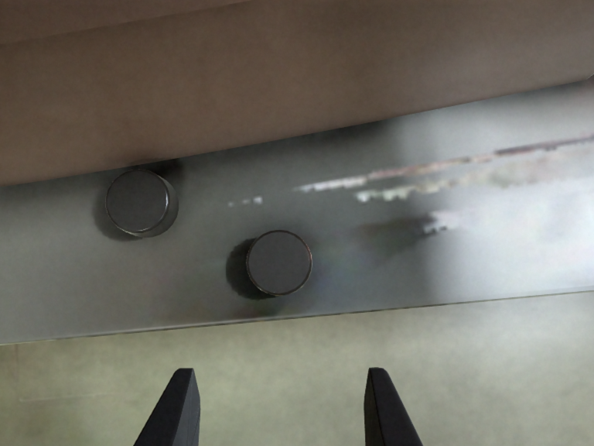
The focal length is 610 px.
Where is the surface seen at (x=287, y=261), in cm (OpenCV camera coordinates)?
(-0.2, 1.0, 15.4)

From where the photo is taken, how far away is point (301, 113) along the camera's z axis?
0.147 m

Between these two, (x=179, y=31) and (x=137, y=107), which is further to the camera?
(x=137, y=107)

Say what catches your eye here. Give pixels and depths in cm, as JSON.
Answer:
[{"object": "dark grey cap", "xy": [153, 204], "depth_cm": 15.6}]

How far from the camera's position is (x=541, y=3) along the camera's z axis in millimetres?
108

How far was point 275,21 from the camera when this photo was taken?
9.5 cm

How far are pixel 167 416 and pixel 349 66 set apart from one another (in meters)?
0.074

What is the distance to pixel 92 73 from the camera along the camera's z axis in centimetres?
10.2

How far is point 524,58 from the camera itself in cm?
13.8

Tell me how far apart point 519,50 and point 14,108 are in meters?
0.104

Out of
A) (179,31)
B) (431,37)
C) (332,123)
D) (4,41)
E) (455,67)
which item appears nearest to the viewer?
(4,41)

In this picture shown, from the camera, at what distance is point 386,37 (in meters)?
0.110

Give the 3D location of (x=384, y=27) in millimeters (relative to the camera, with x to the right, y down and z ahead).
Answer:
(15, -34, 106)

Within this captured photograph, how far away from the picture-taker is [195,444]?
11.9cm

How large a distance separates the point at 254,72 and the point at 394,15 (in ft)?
0.094

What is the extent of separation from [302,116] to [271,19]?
5.6 cm

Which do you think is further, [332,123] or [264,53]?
[332,123]

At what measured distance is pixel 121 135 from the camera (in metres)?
0.139
